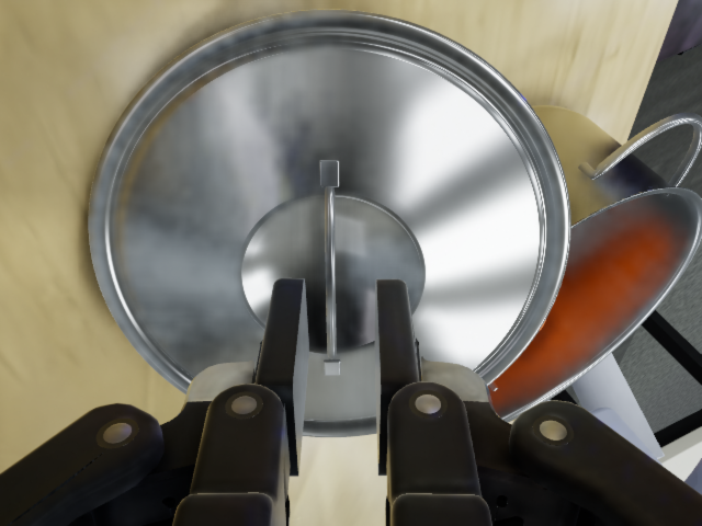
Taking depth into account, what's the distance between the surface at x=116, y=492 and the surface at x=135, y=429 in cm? Approximately 0.9 cm
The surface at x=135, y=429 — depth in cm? Approximately 10.3 cm
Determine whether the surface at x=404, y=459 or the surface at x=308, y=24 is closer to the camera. The surface at x=404, y=459
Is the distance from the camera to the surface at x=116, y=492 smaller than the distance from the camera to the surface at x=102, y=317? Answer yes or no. Yes
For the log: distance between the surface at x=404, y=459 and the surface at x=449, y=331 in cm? Approximately 8.4 cm
